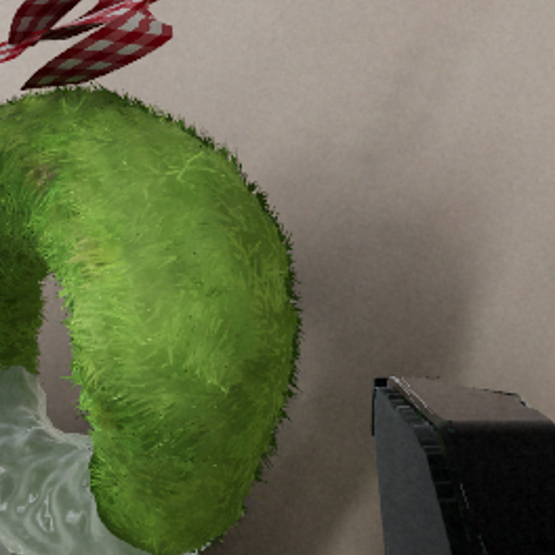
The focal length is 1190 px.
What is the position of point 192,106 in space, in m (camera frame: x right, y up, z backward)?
(-0.016, 0.032, -0.217)

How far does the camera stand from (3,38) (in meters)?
0.296

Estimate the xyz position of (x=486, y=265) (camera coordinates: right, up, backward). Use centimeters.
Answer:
(2.6, 0.2, -15.0)

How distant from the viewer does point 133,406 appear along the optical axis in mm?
116

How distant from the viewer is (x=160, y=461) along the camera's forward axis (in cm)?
11.7

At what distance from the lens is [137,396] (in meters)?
0.115

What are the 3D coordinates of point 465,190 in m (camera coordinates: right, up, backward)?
(0.025, 0.012, -0.159)

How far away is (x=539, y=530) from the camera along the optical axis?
0.209 ft

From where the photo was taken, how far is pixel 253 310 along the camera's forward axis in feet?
0.376

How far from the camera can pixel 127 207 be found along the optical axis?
4.53 inches

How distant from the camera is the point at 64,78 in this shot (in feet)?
0.428

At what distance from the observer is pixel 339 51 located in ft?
0.637
